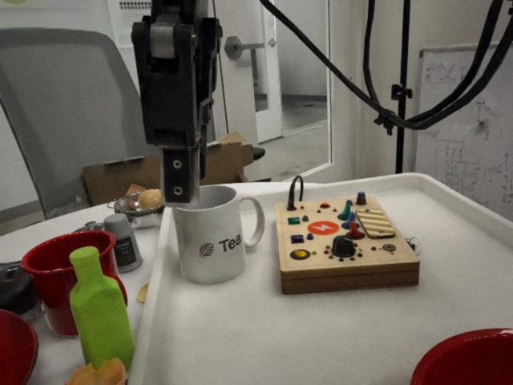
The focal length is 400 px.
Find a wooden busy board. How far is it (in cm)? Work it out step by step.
Pixel: (317, 249)
Edges: (278, 246), (415, 237)
Span in pixels = √((415 − 278)² + (246 − 237)²) = 137 px
True span ≈ 16.9 cm
Distance from the camera = focal length × true span / span in pixels = 400 × 16.9 / 137 = 49.3 cm
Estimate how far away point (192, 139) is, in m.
0.195
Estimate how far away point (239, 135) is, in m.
1.194
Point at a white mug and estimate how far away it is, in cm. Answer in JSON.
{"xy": [216, 244], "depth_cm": 45.0}
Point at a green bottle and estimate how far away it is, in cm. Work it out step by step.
Pixel: (104, 316)
Edges: (83, 247), (111, 358)
Span in pixels = √((111 − 83)² + (358 − 247)²) = 114 px
True span ≈ 9.7 cm
Distance from the camera = focal length × true span / span in pixels = 400 × 9.7 / 114 = 34.0 cm
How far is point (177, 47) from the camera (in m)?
0.176
